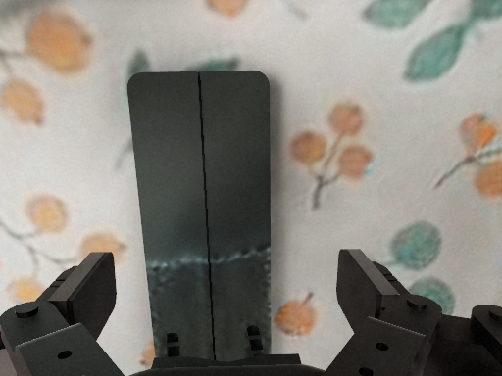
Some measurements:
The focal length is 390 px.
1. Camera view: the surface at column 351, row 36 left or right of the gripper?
right
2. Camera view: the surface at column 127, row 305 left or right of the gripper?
left
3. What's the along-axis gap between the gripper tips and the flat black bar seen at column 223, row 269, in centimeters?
4.2 centimeters
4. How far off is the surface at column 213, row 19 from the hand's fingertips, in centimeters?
11.2 centimeters
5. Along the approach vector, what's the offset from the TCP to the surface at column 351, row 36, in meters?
0.055 meters
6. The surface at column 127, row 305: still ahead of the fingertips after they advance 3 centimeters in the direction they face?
yes
